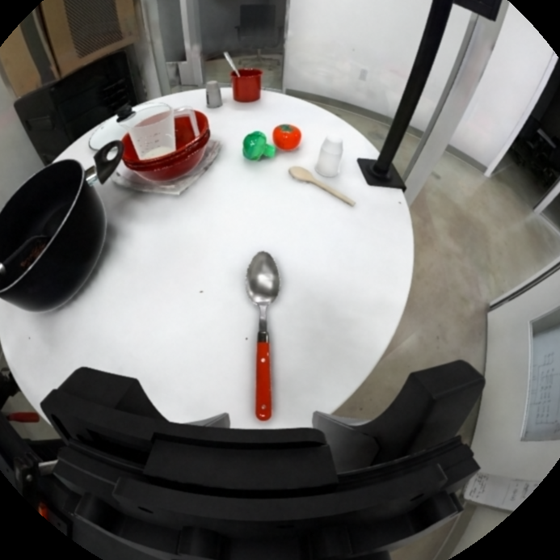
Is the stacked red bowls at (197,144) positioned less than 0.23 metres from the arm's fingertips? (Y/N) N
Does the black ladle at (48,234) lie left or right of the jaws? left
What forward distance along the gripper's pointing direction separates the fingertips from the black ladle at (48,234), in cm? 19.8 centimetres
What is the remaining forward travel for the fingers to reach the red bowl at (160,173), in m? 0.252 metres
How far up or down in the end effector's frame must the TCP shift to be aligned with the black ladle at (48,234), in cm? up: 10.8 centimetres
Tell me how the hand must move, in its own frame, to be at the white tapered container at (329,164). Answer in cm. right: 10.5 centimetres, then up: 20.2 centimetres, then forward: 29.3 centimetres
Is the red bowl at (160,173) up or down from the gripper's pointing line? up
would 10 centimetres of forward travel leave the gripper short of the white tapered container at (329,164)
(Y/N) Y
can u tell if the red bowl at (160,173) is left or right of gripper left
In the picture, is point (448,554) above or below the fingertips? below
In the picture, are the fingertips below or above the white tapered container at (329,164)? below
